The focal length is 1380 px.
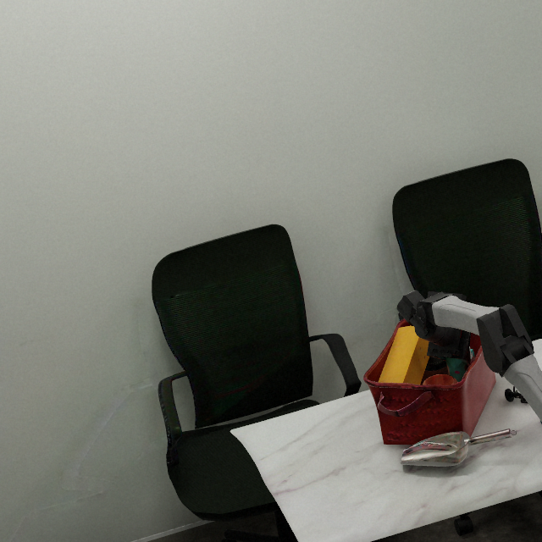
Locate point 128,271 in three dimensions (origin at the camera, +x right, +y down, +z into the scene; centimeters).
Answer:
(-42.0, 0.1, 406.6)

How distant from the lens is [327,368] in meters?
4.338

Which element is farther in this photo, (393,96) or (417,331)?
(393,96)

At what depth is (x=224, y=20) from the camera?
3899 millimetres

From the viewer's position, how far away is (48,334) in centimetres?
406.6

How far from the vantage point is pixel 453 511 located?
2997 mm

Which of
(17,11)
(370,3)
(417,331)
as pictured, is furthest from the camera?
(370,3)

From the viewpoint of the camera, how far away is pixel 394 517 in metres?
3.001

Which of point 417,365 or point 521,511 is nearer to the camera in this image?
point 417,365

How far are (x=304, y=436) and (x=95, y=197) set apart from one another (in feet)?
3.354

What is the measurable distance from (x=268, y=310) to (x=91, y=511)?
2.824 ft

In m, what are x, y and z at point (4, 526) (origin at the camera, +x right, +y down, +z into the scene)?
(-0.816, 0.782, 4.229)

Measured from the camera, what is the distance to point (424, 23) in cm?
405.3

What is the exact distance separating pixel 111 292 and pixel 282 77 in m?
0.806

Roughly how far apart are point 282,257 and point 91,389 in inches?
27.55

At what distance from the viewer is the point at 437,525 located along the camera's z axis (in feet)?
13.888

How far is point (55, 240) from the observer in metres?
3.979
